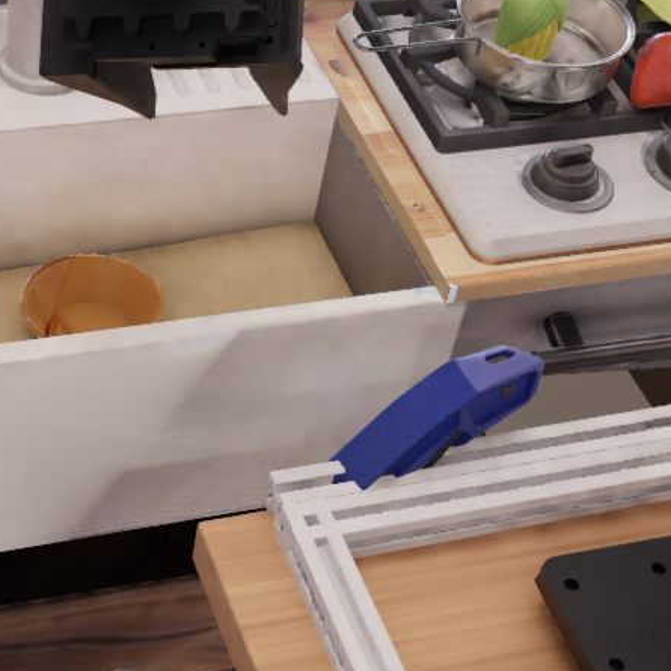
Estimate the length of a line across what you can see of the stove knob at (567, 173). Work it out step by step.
True span ≈ 3.4 cm
Opposite edges: (530, 179), (597, 170)
Apparent span = √((597 - 530)² + (179 - 170)²) = 68 px
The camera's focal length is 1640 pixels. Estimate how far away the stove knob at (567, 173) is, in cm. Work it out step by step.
Distance = focal length × true span / apparent span = 1640 × 3.4 / 68 = 82.0 cm
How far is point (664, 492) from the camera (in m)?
0.726
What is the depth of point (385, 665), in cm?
63.3
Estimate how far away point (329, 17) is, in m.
0.977
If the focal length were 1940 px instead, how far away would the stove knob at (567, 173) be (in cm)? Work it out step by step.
Distance = focal length × true span / apparent span = 1940 × 3.4 / 68 = 97.0 cm
